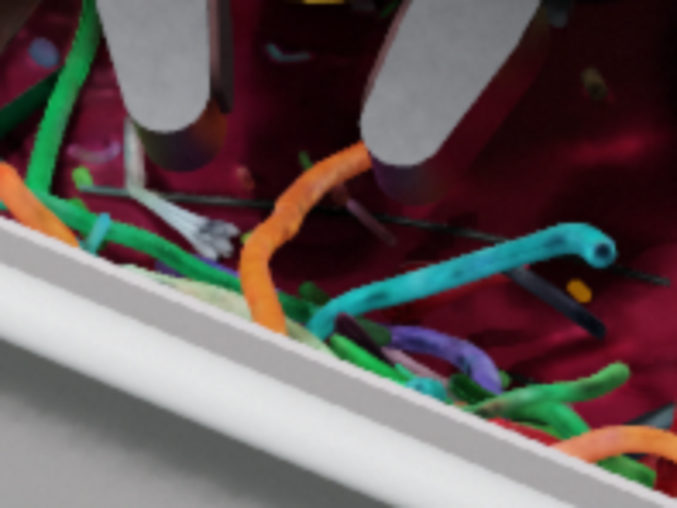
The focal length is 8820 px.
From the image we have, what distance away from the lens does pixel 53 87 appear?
7.361ft

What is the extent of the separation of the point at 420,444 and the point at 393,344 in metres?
0.71

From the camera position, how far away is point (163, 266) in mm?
2141

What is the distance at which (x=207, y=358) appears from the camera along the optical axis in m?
1.43

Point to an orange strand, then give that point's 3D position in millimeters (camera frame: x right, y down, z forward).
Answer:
[283, 224], at (-13, -7, 2113)

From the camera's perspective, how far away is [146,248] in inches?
83.55

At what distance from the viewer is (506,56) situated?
6.865ft

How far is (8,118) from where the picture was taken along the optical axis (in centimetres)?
222.8

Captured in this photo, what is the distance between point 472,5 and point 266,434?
2.235 ft

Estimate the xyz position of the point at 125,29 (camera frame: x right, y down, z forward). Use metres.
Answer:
(-0.051, -0.054, 2.104)

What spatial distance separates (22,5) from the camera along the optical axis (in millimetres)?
2264

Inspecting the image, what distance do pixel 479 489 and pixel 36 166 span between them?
817 mm

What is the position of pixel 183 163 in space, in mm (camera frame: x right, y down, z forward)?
(-37, -22, 2120)

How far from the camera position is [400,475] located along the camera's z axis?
1416mm
